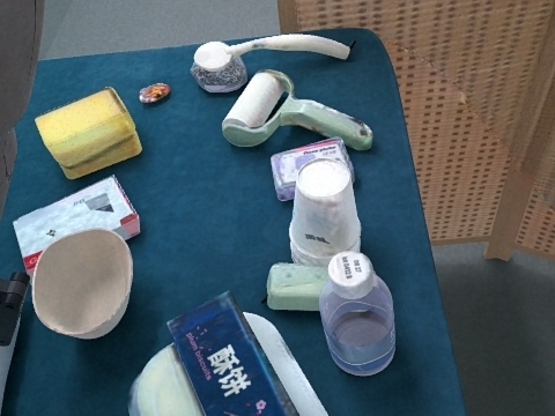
<question>Check: the clear bottle at x=364, y=346 nearer than 0.2m to camera?
[A] Yes [B] No</question>
<answer>B</answer>
<question>distance camera the beige bowl at x=74, y=298
[A] 0.26m [B] 1.26m [C] 0.58m</question>
<answer>C</answer>
<question>I need to know which is nearer the camera, the dark blue long box at x=217, y=358 or the yellow block at x=74, y=123.
[A] the yellow block [B] the dark blue long box</question>
<answer>B</answer>
<question>Determine whether the surface at x=20, y=61 is located at a distance greater than 0.1m from the camera.
[A] No [B] Yes</question>
<answer>B</answer>
<question>Camera-wise, the surface at x=120, y=118 or the surface at x=428, y=290, which is closer?
[A] the surface at x=120, y=118 [B] the surface at x=428, y=290</question>
<answer>B</answer>
<question>What distance separates the surface at x=310, y=363 from the camera?
[A] 0.12m [B] 0.52m [C] 0.06m [D] 0.25m</question>
<answer>B</answer>
<question>Is the separation between the surface at x=494, y=154 and the camera under 0.6m?
[A] No [B] Yes</question>
<answer>A</answer>
<question>Depth reading at the surface at x=137, y=82?
[A] 0.84m [B] 2.11m [C] 3.34m [D] 1.33m</question>
<answer>A</answer>
